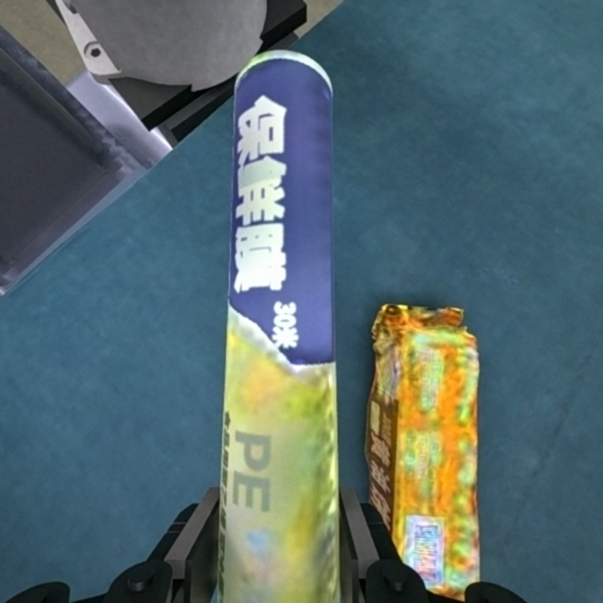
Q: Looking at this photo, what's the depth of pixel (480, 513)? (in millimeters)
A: about 205 mm
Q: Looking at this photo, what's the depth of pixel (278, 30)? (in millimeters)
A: about 248 mm
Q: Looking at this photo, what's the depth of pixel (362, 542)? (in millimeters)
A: about 74 mm
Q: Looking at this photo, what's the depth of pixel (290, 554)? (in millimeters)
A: about 77 mm
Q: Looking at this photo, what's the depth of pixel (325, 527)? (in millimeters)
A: about 82 mm
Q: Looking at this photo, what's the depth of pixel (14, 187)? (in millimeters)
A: about 323 mm
